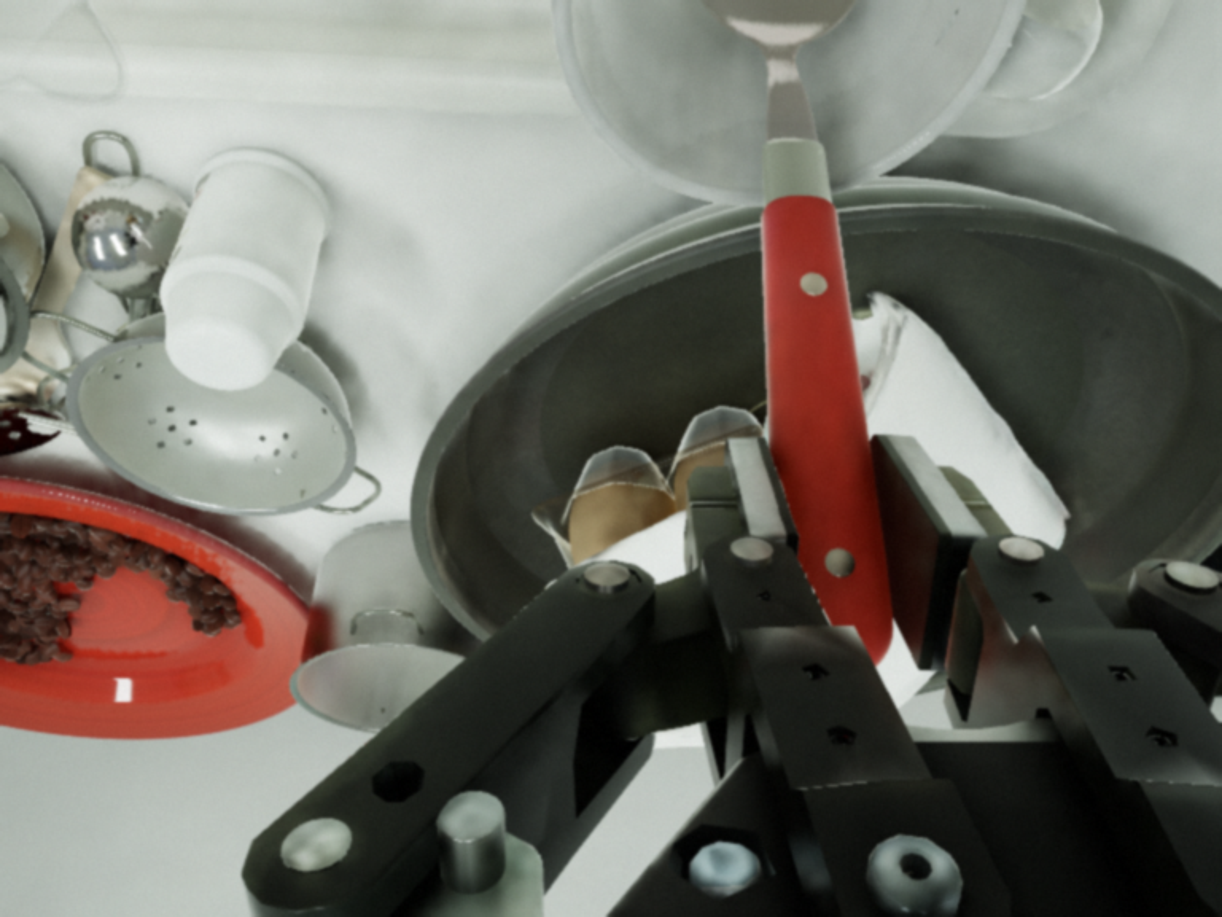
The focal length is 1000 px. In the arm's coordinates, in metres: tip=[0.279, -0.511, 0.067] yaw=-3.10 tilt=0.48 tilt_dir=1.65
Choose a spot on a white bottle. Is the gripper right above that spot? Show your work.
White bottle: pixel (261, 217)
Spot straight below the gripper: (722, 6)
Offset right in the picture ≈ -0.132 m
Offset up in the picture ≈ -0.049 m
Picture right, in the arm's axes = (cos(yaw), sin(yaw)) = (cos(-3.10), sin(-3.10)) = (-0.999, -0.042)
Picture up, in the arm's axes = (-sin(yaw), cos(yaw)) = (0.042, -0.999)
Move = offset right × picture right + offset up × picture up = -0.132 × (-0.999, -0.042) + (-0.049) × (0.042, -0.999) = (0.130, 0.054) m
New position = tip + move = (0.279, -0.511) + (0.130, 0.054) = (0.409, -0.457) m
Distance to move = √(0.130² + 0.054²) = 0.141 m
Lined up (within 0.02 m)? 0.141 ≥ 0.02, so no
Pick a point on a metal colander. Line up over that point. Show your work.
Metal colander: pixel (207, 483)
Spot straight below the gripper: (722, 6)
Offset right in the picture ≈ -0.187 m
Offset up in the picture ≈ -0.174 m
Picture right, in the arm's axes = (cos(yaw), sin(yaw)) = (cos(-3.10), sin(-3.10)) = (-0.999, -0.042)
Picture up, in the arm's axes = (-sin(yaw), cos(yaw)) = (0.042, -0.999)
Move = offset right × picture right + offset up × picture up = -0.187 × (-0.999, -0.042) + (-0.174) × (0.042, -0.999) = (0.180, 0.182) m
New position = tip + move = (0.279, -0.511) + (0.180, 0.182) = (0.459, -0.329) m
Distance to move = √(0.180² + 0.182²) = 0.256 m
Lined up before the move (within 0.02 m)? 0.256 ≥ 0.02, so no
